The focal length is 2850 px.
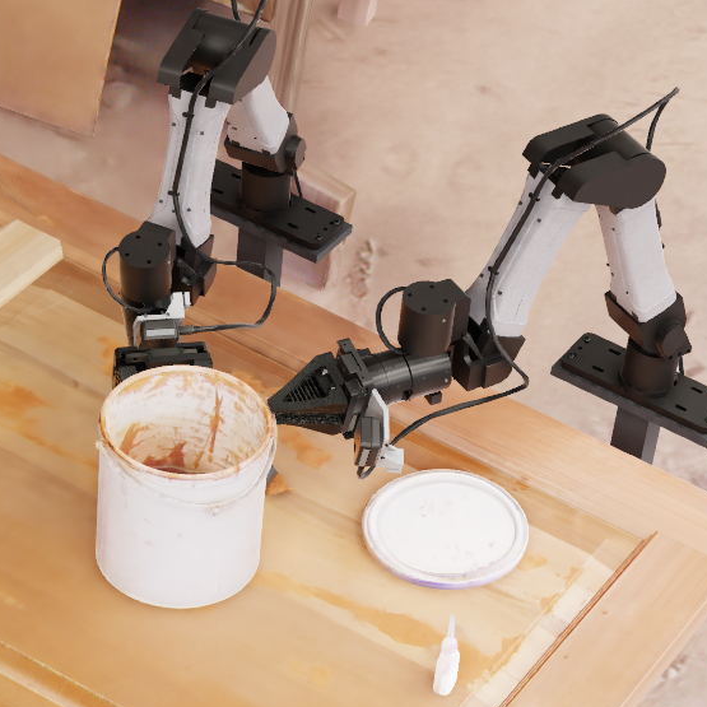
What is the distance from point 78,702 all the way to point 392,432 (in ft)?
1.819

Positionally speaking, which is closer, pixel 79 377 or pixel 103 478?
pixel 103 478

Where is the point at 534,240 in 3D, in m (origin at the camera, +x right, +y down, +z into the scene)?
(0.191, -0.119, 3.007)

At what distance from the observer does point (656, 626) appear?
119.68 inches

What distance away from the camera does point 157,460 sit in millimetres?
3097

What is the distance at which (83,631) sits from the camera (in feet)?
9.735

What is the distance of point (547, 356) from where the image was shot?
15.354ft

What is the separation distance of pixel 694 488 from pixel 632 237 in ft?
1.032

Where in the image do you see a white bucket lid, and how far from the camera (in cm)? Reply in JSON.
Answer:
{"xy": [489, 525], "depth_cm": 313.1}

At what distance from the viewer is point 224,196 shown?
138.40 inches

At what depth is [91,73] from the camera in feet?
16.221

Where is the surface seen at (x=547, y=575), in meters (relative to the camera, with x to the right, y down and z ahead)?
(0.211, 0.241, 3.092)

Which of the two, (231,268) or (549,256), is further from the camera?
(231,268)

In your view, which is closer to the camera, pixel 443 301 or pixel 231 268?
pixel 443 301

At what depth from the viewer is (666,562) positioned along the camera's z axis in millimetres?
3118

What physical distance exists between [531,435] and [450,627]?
1.390 ft

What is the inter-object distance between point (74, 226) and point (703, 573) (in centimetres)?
90.8

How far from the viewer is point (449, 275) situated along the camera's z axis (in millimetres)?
4815
